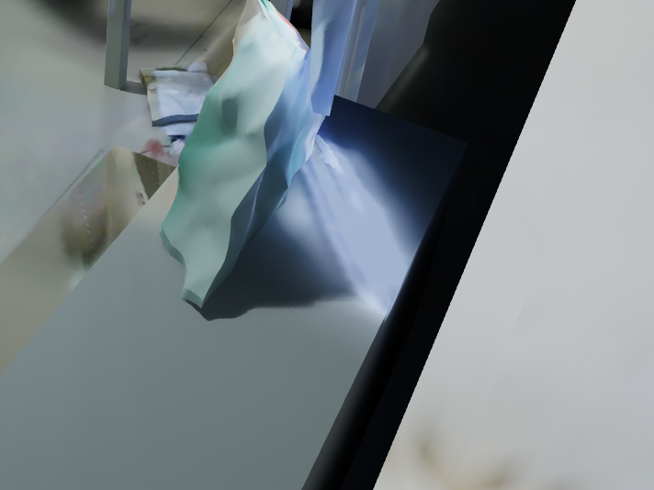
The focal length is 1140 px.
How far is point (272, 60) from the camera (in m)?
1.53
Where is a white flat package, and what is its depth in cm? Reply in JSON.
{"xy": [164, 100], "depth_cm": 256.5}
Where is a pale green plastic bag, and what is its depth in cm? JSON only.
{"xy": [262, 119], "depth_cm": 151.3}
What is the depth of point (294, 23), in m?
2.97
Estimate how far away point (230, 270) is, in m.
1.55
